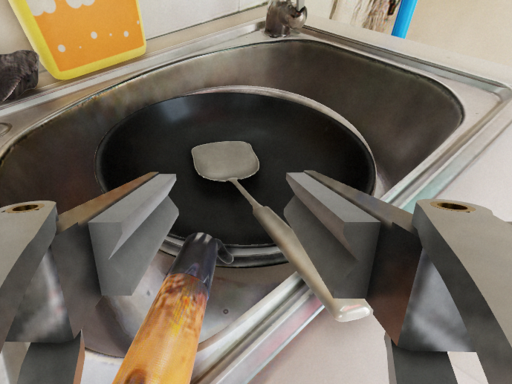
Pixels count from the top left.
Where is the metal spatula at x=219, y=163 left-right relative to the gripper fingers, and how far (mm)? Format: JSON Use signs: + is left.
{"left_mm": 17}
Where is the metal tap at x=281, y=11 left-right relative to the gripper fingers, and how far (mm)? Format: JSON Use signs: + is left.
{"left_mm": -78}
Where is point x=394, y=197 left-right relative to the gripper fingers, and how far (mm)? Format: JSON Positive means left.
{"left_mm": -136}
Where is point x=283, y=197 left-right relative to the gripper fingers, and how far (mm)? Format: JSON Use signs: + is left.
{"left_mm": -75}
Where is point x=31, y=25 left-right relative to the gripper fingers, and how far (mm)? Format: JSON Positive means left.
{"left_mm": 230}
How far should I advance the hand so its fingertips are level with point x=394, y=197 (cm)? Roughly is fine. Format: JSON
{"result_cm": 10}
